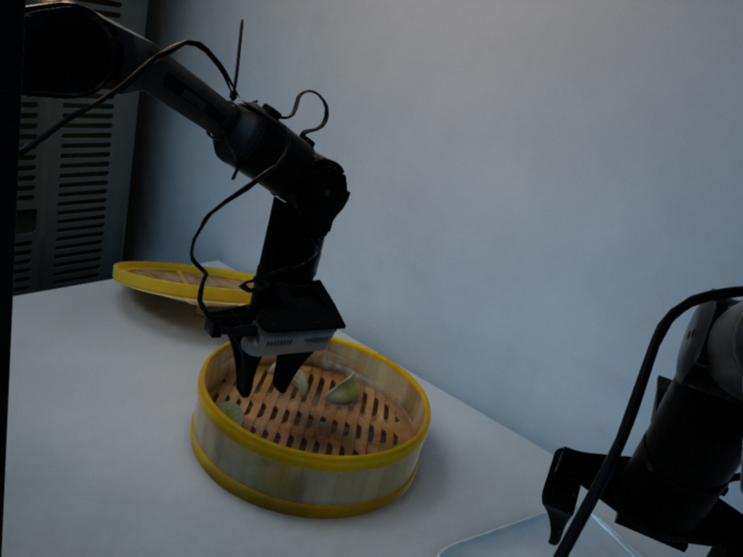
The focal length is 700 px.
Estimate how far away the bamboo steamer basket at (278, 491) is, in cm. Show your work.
Actual size: about 23.5 cm
Edges: (195, 405), (422, 445)
Apparent size = sqrt((422 - 195)^2 + (445 - 405)^2) = 230 px
Distance from the camera = focal length * actual size / apparent size = 700 * 23.5 / 230 = 71.5 cm
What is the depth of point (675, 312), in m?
0.25
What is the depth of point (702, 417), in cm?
40.9
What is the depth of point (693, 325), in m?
0.41
